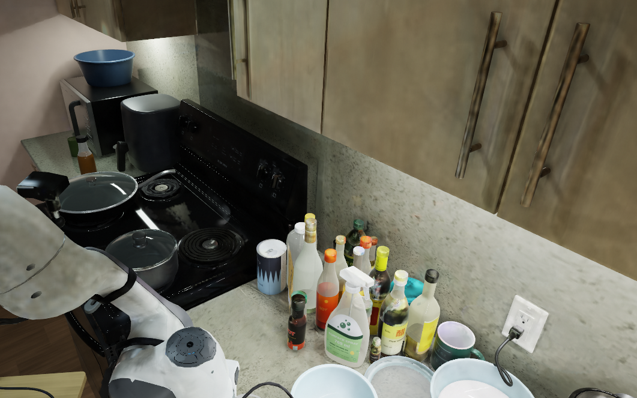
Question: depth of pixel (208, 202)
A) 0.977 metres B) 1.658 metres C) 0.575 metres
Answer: B) 1.658 metres

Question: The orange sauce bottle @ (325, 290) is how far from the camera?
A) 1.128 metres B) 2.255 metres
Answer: A) 1.128 metres

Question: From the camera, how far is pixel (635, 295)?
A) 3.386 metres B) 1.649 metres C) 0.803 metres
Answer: C) 0.803 metres

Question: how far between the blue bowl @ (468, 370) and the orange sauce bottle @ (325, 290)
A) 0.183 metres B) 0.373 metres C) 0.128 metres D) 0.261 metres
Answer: B) 0.373 metres

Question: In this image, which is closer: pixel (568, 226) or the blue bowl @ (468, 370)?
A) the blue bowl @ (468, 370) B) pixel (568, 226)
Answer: B) pixel (568, 226)

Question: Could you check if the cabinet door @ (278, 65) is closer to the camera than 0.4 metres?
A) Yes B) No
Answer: B) No

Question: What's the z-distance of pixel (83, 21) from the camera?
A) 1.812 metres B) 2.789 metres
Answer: A) 1.812 metres

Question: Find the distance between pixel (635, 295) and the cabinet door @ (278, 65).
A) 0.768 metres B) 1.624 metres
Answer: A) 0.768 metres

